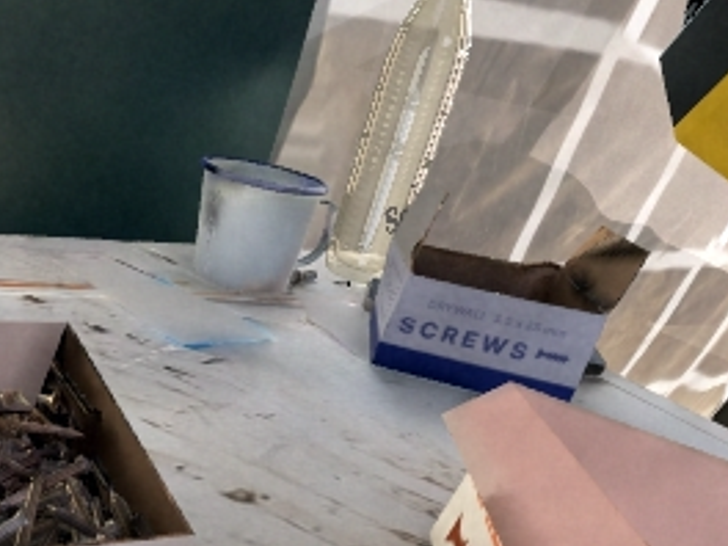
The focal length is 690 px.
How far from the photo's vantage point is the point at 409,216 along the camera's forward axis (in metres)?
0.468

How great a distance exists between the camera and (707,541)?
0.161 meters

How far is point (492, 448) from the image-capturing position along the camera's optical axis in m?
0.199

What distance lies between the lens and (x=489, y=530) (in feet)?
0.725

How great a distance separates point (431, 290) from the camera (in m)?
0.412

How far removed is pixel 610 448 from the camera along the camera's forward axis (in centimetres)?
20.7

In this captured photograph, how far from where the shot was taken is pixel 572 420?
0.221m

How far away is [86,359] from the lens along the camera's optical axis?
188mm

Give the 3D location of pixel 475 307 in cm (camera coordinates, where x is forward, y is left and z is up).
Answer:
(41.6, -5.4, -2.4)
